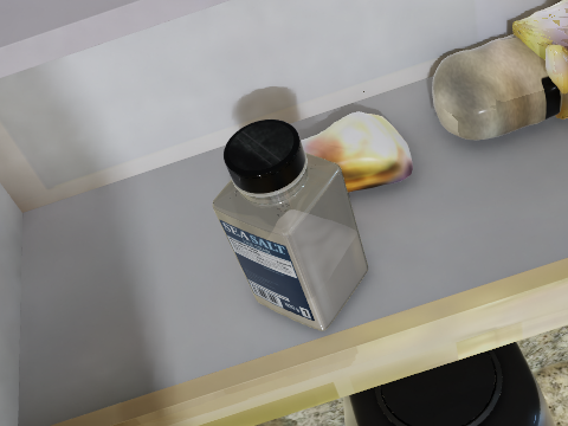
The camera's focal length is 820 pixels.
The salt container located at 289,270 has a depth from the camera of 23.4 inches.
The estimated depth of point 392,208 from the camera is 28.2 inches.
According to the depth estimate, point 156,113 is 30.7 inches from the camera.
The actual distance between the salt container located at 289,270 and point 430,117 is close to 10.4 inches.
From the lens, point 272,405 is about 26.4 inches away.
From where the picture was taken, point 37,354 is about 27.9 inches away.
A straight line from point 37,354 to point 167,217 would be 6.8 inches long.
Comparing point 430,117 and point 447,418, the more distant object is point 447,418.
